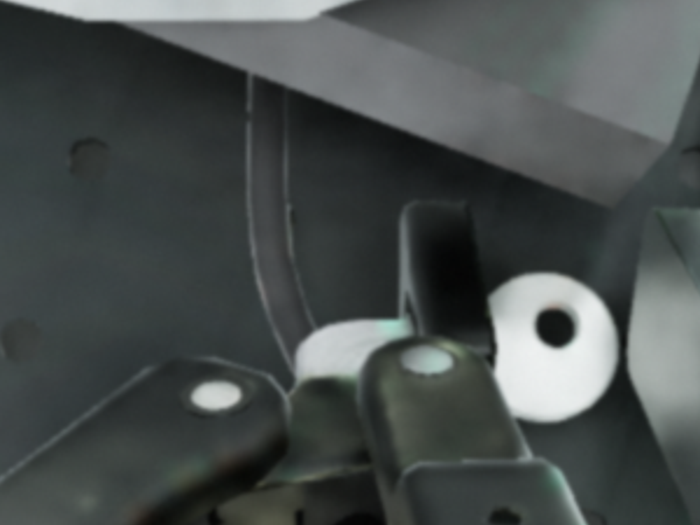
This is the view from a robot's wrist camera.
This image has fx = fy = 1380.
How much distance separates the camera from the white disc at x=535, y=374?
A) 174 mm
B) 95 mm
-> A
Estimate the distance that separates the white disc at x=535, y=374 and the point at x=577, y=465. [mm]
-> 13 mm
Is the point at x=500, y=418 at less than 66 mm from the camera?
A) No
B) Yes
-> A
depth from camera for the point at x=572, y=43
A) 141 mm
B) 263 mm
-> A
